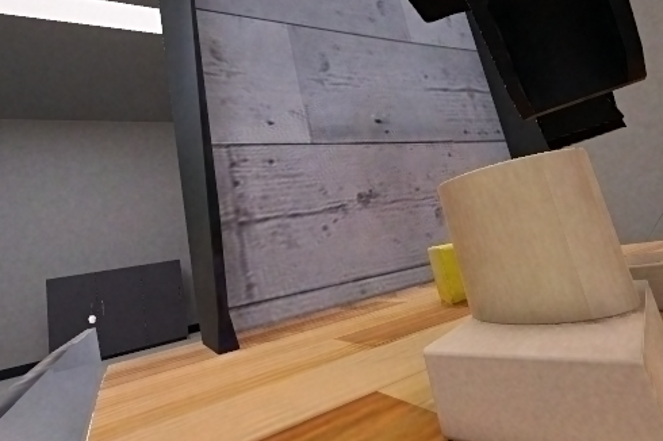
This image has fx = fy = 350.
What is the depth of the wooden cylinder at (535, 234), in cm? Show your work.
Physical size ≈ 3.0 cm
Opposite edges: (515, 159), (559, 323)
Size in the image = sqrt((559 - 515)^2 + (323 - 159)^2) = 170 px
Distance = focal length * physical size / size in the image = 350 * 3.0 / 170 = 6.2 cm
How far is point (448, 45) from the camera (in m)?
0.381
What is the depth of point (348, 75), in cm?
30.9
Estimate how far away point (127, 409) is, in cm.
10.9
